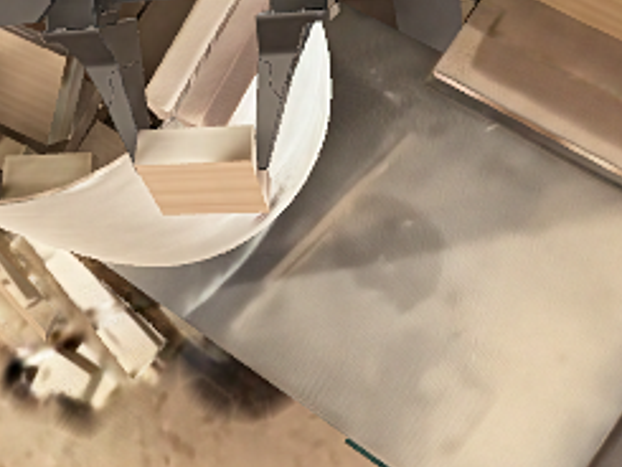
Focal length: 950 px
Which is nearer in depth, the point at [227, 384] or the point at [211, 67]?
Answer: the point at [211, 67]
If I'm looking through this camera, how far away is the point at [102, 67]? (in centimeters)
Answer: around 40.5 cm
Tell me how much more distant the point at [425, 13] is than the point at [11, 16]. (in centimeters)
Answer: around 88.1 cm
